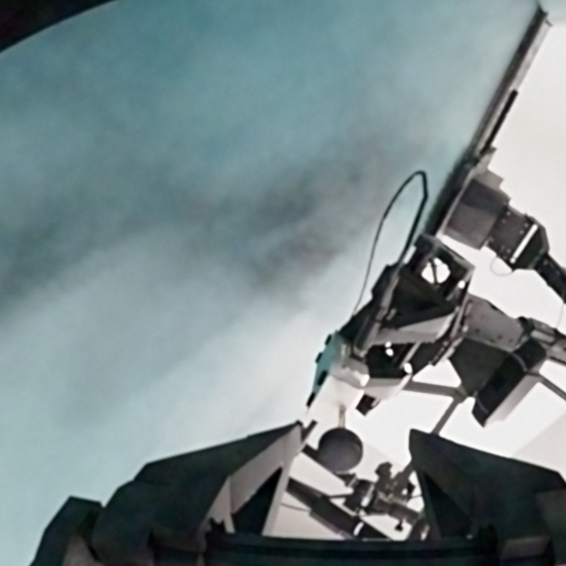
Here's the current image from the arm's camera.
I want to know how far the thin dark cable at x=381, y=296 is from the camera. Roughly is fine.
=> 20 cm
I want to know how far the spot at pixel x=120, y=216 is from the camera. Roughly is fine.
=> 12 cm
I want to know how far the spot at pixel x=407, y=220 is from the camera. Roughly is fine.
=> 50 cm
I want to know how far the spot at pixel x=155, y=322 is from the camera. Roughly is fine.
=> 17 cm
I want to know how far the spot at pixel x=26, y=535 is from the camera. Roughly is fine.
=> 13 cm
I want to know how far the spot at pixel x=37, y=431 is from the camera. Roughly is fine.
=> 12 cm
